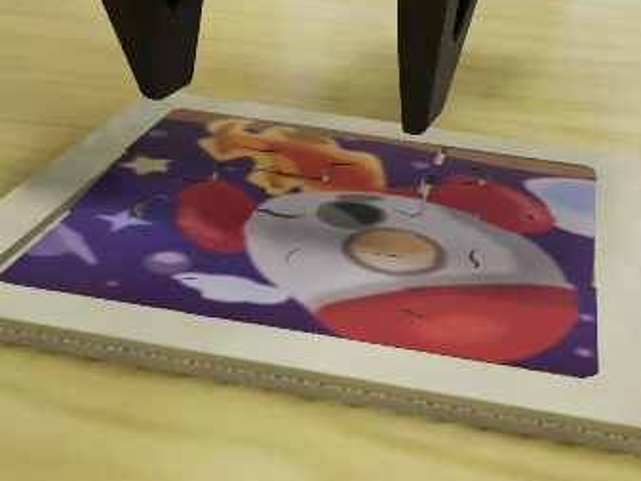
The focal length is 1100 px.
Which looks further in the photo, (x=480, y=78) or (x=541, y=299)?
(x=480, y=78)

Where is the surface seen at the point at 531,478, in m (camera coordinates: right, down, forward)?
(0.026, 0.029, 0.135)

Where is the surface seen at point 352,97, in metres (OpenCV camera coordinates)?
(0.008, -0.036, 0.276)

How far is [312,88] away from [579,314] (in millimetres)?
132

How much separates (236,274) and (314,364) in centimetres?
2.8

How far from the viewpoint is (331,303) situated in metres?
0.164

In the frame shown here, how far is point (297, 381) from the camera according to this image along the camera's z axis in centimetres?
14.7

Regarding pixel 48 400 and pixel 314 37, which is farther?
pixel 314 37

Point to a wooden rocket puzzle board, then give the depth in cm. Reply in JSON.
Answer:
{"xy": [99, 326], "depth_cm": 15.3}

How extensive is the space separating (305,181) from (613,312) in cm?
6.7

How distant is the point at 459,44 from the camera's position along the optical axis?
0.601 feet

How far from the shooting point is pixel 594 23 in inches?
14.77

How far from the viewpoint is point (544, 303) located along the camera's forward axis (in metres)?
0.169

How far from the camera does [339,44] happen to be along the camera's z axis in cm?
32.3

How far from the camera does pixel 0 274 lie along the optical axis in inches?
6.51

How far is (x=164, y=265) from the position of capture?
172 mm

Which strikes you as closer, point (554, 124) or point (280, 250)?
point (280, 250)

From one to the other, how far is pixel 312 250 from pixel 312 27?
0.568 ft
